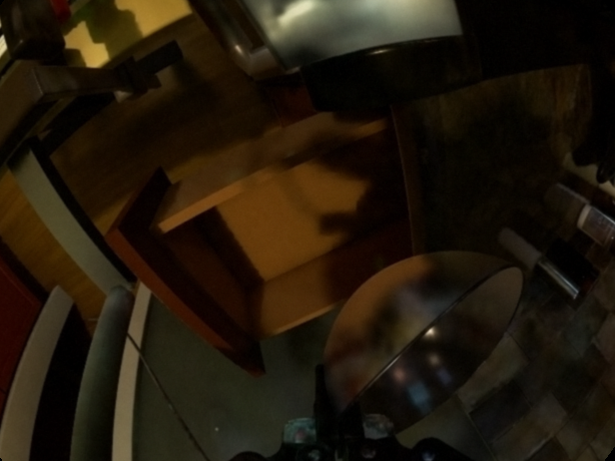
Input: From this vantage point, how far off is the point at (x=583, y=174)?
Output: roughly 205 mm
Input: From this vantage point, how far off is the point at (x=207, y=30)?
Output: roughly 683 mm
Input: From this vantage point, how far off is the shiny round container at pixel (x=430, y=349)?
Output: roughly 152 mm
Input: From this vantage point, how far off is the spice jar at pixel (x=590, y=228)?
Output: roughly 241 mm
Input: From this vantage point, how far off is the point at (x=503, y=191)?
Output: roughly 156 mm
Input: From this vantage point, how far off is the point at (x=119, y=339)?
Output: roughly 173 mm
